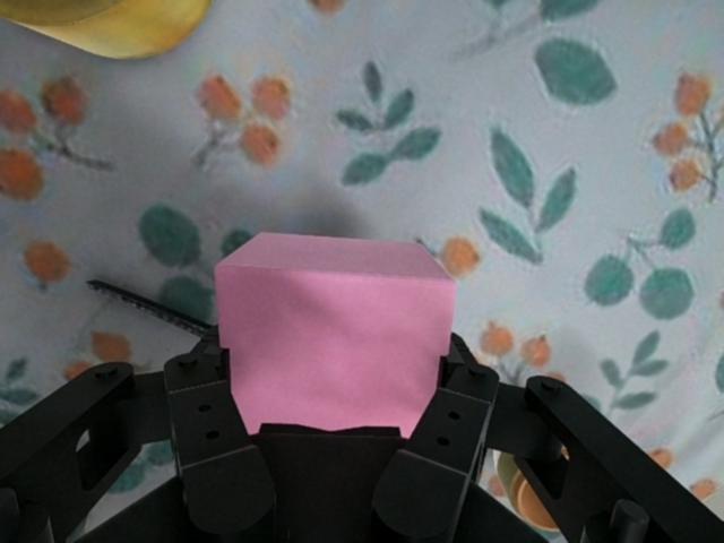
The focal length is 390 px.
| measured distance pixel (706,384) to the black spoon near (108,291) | 37 centimeters |
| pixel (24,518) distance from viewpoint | 7 centimeters |
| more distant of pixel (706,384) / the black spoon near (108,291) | pixel (706,384) |
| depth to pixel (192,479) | 6 centimeters |
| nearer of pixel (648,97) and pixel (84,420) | pixel (84,420) |
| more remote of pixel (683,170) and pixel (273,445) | pixel (683,170) |
